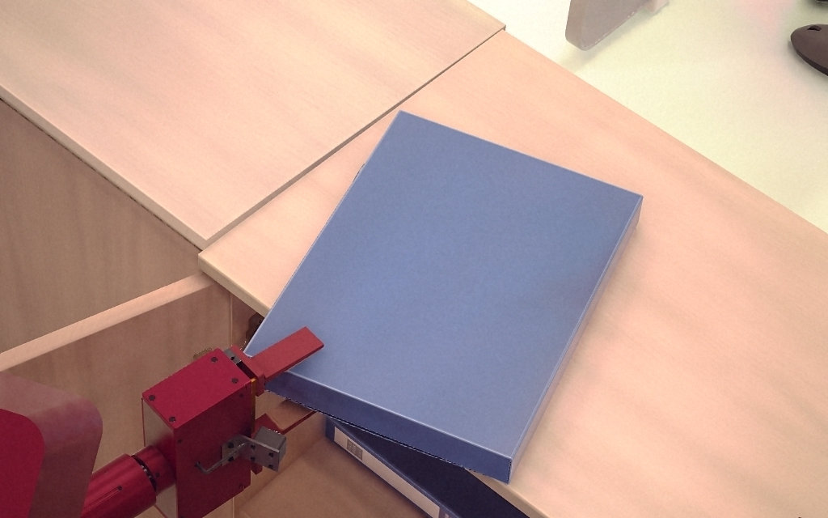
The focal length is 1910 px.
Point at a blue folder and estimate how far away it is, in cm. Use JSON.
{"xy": [459, 239], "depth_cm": 163.6}
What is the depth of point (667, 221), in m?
1.718
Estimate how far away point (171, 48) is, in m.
1.818
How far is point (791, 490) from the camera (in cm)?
153.4
